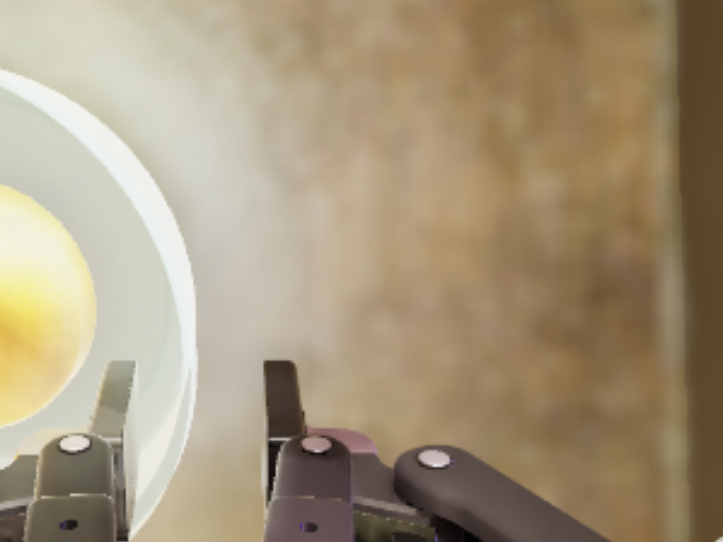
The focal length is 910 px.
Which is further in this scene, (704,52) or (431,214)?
(431,214)

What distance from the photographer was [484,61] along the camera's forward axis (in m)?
0.226

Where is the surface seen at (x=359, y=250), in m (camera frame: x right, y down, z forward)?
(-0.001, -0.005, 0.242)

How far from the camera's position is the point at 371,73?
22.8 centimetres

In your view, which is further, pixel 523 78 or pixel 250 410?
pixel 250 410

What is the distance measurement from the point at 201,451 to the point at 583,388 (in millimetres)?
107

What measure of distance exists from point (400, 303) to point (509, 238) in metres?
0.032

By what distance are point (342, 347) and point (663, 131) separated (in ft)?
0.309

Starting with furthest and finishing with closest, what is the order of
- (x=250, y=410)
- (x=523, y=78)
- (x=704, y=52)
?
1. (x=250, y=410)
2. (x=523, y=78)
3. (x=704, y=52)

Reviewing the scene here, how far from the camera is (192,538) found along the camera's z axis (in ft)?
0.893

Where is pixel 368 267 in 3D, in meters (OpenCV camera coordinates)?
(0.001, -0.001, 0.243)

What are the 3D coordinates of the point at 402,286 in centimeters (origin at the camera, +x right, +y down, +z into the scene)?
(1.0, 0.4, 24.4)

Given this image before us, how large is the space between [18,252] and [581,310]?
143 millimetres

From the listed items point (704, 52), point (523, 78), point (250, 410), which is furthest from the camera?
point (250, 410)

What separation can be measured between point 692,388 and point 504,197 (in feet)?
0.210

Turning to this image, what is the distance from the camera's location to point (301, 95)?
231mm

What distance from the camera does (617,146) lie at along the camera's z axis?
0.755 ft

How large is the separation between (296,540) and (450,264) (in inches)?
5.27

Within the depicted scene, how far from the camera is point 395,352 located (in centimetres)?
24.9

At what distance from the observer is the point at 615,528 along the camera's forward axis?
26.1 cm

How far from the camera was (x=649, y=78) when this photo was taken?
22.5 centimetres

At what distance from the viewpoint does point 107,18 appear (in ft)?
0.746

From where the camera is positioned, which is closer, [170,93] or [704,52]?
[704,52]
